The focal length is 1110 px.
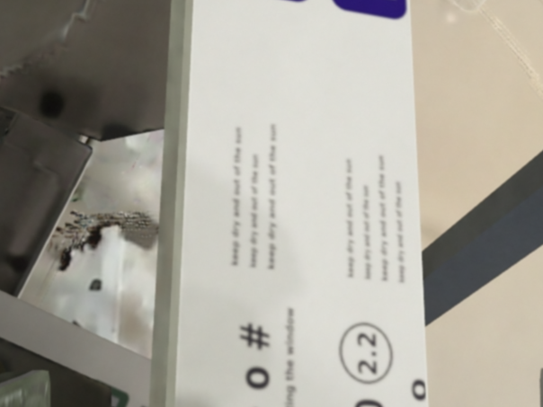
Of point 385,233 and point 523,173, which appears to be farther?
point 523,173

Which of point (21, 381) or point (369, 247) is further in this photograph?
point (369, 247)

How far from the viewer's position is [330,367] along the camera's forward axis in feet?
0.762

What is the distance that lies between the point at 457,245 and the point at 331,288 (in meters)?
0.704

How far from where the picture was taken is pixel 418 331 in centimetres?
24.1

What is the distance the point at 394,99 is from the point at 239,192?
47 millimetres

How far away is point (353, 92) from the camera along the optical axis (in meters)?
0.258

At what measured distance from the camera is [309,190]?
24.5 centimetres

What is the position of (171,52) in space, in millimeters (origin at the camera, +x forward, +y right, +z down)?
(265, -24, -36)

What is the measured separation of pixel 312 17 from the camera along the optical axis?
10.31 inches

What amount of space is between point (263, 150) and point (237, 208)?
0.61 inches

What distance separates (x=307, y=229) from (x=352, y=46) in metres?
0.049

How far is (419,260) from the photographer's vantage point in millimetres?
247

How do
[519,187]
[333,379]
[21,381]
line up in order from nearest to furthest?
[21,381]
[333,379]
[519,187]

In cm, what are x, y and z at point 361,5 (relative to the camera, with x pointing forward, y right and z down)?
(26.7, 2.2, -4.8)

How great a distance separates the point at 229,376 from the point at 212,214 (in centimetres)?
3.5

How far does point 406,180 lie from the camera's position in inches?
9.99

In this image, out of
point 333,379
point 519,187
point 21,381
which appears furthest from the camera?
point 519,187

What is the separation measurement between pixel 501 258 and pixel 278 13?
26.59 inches

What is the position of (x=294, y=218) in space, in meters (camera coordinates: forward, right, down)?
(0.242, 0.005, 0.003)

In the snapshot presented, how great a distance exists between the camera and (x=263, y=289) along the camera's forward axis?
0.234 metres

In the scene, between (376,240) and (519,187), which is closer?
(376,240)

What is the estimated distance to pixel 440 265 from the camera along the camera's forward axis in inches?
37.31
